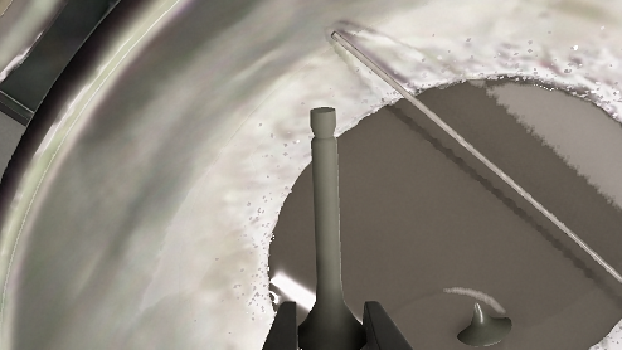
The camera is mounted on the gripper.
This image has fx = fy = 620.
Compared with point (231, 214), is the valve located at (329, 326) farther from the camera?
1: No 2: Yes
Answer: 1
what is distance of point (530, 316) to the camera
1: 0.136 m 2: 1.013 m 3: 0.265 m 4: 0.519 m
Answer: 3
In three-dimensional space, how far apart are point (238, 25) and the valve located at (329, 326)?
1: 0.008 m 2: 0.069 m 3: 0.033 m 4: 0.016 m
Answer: 2
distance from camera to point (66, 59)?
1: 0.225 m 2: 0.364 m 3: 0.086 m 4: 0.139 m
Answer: 1
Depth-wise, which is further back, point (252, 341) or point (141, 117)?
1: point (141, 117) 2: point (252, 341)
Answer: 2
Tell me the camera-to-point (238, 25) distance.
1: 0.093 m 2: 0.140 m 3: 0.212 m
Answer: 2
